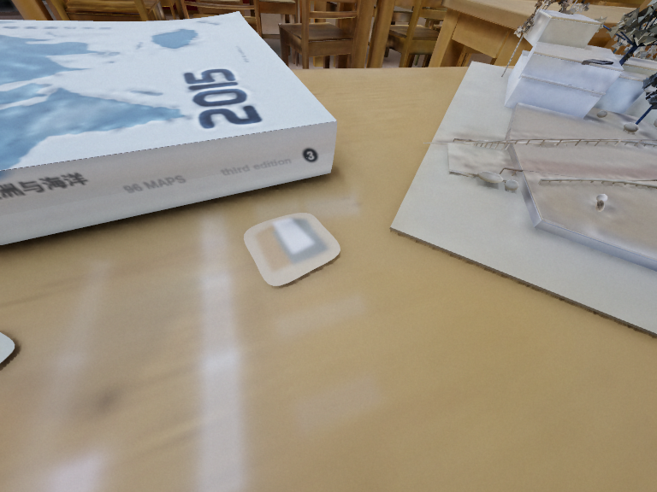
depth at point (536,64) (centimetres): 20
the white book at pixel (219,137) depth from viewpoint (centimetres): 10
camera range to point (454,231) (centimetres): 12
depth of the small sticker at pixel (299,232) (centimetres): 11
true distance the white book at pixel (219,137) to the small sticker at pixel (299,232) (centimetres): 5
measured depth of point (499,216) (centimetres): 12
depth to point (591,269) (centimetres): 11
